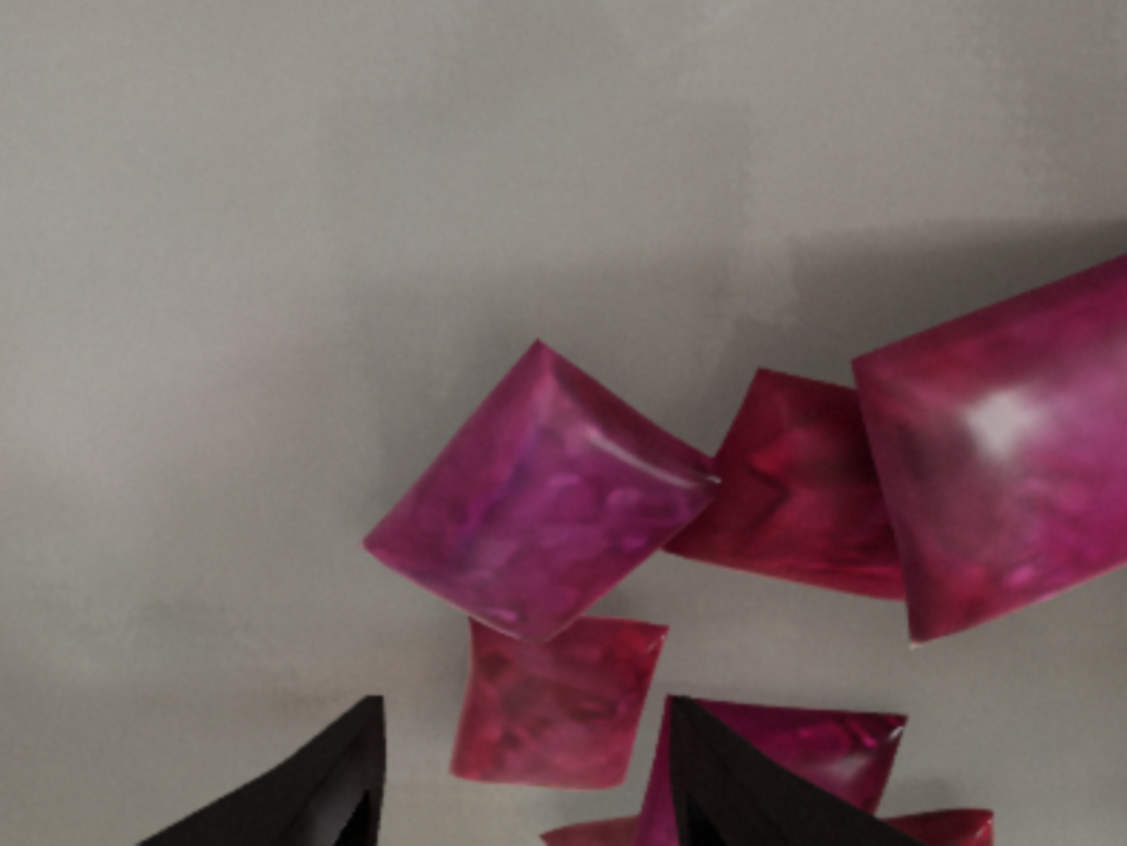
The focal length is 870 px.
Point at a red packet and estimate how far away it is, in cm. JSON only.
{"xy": [580, 742], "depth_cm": 15.2}
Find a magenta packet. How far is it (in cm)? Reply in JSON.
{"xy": [1119, 401], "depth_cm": 10.6}
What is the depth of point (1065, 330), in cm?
10.3
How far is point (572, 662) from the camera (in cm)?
14.3
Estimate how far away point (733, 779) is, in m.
0.10
